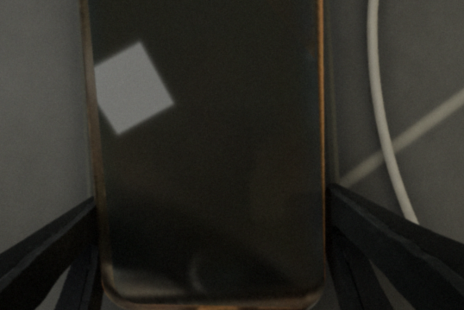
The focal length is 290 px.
The gap between the jaw tips and the thin white charging cable at (373,22) is about 89 mm.
